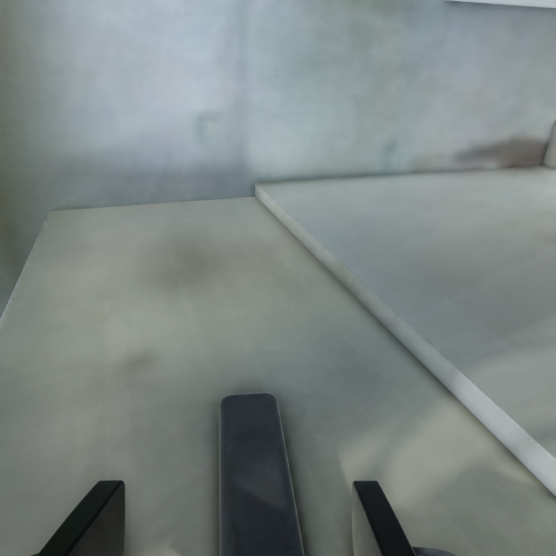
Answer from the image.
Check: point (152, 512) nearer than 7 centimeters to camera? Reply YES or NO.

NO

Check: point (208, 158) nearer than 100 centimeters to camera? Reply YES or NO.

YES

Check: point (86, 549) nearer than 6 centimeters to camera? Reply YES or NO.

NO

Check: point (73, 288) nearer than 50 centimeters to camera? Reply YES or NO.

YES

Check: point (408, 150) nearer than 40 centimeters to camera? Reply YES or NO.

NO

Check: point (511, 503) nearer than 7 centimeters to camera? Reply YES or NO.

NO

